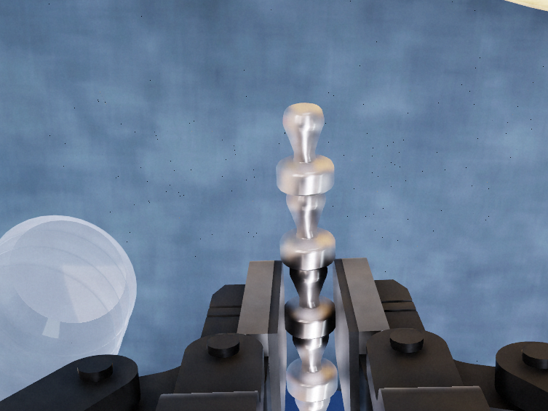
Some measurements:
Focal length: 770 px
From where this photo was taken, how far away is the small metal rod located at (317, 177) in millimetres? Roughly 141 mm from the viewpoint.
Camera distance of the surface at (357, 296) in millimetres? 137 mm from the camera.
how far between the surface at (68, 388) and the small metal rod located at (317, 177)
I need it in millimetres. ~58 mm
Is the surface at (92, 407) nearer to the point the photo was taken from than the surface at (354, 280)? Yes.
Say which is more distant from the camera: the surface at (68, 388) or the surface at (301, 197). It's the surface at (301, 197).
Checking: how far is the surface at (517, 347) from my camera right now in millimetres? 114 mm or so.
